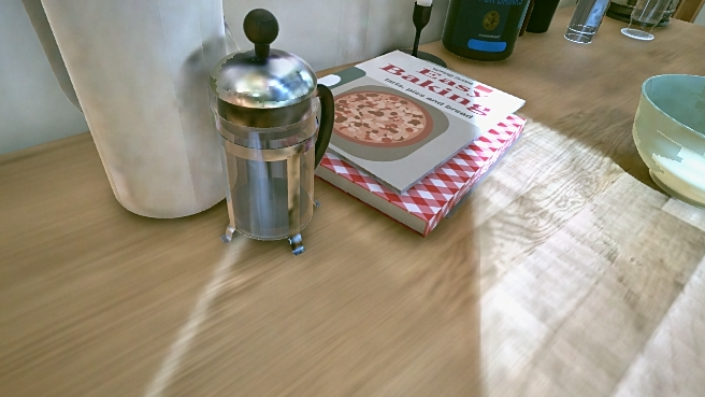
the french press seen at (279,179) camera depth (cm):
30.2
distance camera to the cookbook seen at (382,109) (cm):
49.7
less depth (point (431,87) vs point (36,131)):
point (36,131)
